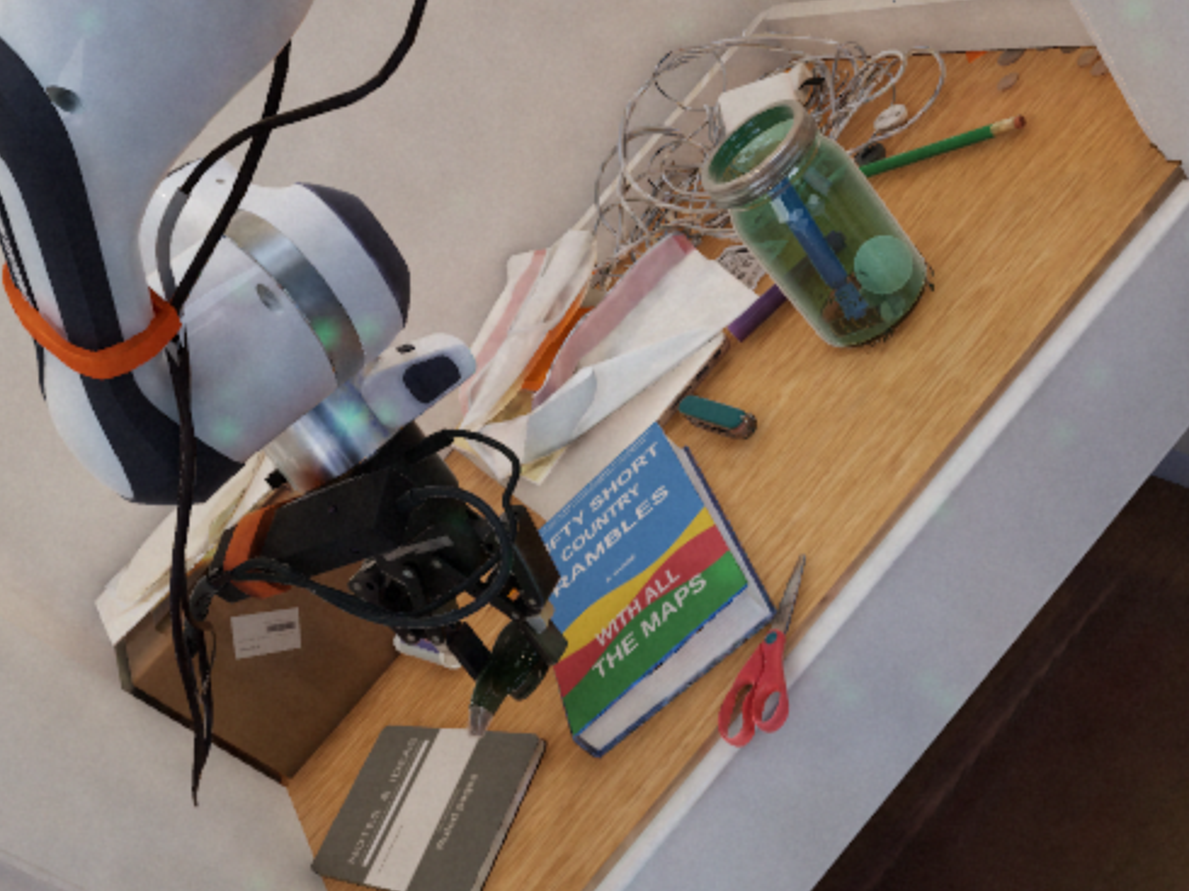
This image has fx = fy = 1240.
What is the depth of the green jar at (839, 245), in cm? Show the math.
Physical span ≈ 9.3 cm
Edge pixels: (783, 291), (887, 206)
Apparent span = √((887 − 783)² + (291 − 206)²) = 134 px
Depth = focal length × physical span ÷ apparent span = 1240 × 9.3 ÷ 134 = 86.1 cm
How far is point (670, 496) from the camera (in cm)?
90.2
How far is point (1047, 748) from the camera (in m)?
1.491
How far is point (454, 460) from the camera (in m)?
1.273
